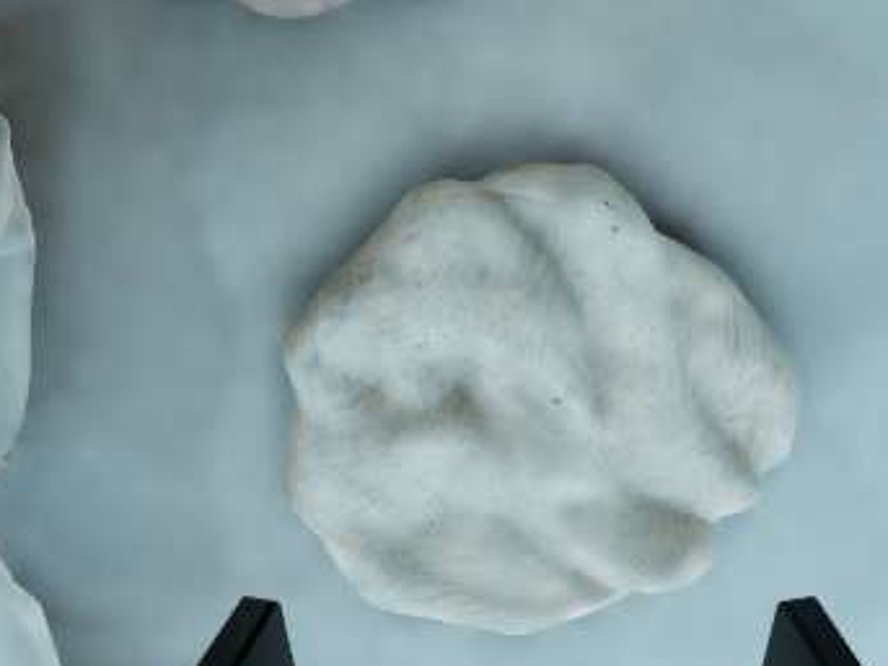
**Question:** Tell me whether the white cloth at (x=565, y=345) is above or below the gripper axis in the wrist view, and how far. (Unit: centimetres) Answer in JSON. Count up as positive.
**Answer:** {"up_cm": 3.3}

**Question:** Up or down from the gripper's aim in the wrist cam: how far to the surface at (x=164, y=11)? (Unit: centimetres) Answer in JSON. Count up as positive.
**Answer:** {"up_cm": 14.4}

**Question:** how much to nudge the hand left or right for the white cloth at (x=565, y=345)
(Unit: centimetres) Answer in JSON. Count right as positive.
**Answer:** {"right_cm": 1.1}

